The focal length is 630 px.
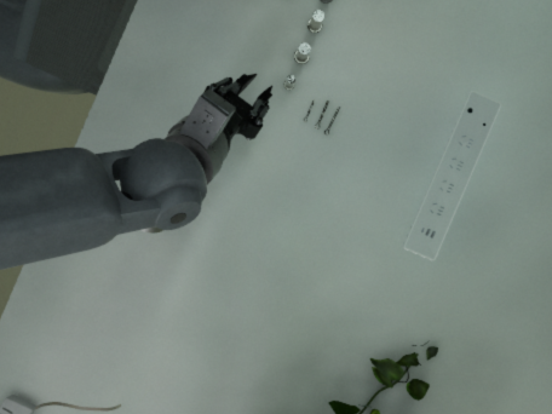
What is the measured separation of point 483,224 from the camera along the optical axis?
1068mm

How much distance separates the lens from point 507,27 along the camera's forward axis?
3.446 ft

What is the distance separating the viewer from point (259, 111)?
0.900 m

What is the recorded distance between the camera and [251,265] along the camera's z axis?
3.479 feet

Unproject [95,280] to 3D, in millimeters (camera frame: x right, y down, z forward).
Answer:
(-298, 120, 1054)

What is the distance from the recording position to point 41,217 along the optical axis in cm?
60.4

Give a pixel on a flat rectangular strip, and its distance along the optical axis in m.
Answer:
[454, 177], 1.058 m

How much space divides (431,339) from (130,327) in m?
0.508

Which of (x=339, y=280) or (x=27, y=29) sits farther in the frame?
(x=339, y=280)

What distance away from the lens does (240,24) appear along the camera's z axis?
3.403 ft

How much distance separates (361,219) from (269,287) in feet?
0.630

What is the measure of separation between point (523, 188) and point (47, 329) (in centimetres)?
83.2

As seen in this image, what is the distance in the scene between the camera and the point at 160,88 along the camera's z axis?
1039mm

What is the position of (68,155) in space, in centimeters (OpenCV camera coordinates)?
(-21.3, -5.3, 65.6)

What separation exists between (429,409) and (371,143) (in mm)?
466

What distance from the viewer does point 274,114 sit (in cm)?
104.7
